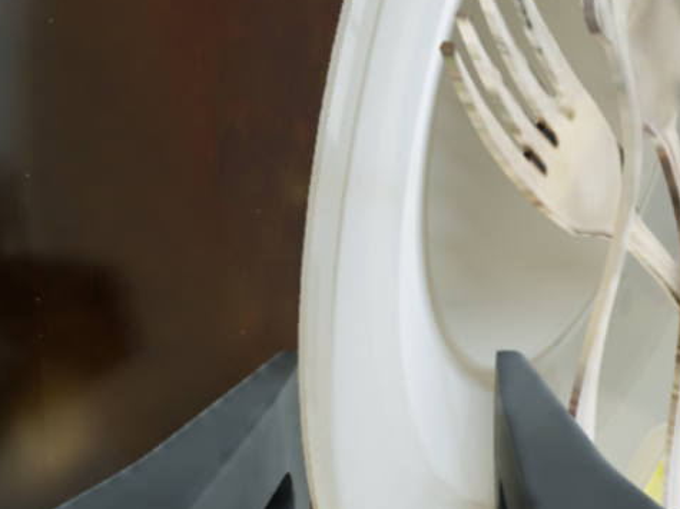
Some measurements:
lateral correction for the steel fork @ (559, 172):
Right.
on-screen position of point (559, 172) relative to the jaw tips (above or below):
Above.
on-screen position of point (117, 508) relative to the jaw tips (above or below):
Below.
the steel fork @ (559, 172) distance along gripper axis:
7.0 cm.
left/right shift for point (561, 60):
Right: 2.5 cm.
